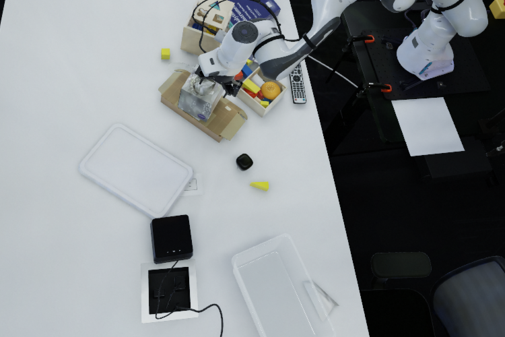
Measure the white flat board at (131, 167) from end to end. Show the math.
Real span: about 31.8 cm
Edge pixels: (95, 144), (179, 197)
Span in pixels = sqrt((179 - 95)^2 + (197 - 144)^2) = 99 px
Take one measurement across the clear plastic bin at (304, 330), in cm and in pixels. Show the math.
Real span: about 20.3 cm
Edge pixels: (251, 315), (314, 285)
Span in pixels = sqrt((314 - 251)^2 + (315 - 285)^2) = 70 px
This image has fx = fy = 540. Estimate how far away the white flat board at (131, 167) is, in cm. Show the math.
Depth = focal length * real span / span in pixels = 540 * 31.8 / 99 = 173.5 cm
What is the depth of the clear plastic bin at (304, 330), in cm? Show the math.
Depth = focal length * real span / span in pixels = 540 * 20.3 / 70 = 156.6 cm
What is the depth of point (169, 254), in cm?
155.7
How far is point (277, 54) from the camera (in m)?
1.48
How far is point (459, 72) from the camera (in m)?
2.05
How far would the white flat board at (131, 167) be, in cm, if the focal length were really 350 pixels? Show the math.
Depth = focal length * real span / span in pixels = 350 * 31.8 / 99 = 112.4 cm
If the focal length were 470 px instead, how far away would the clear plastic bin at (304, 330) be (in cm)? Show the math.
Depth = focal length * real span / span in pixels = 470 * 20.3 / 70 = 136.3 cm
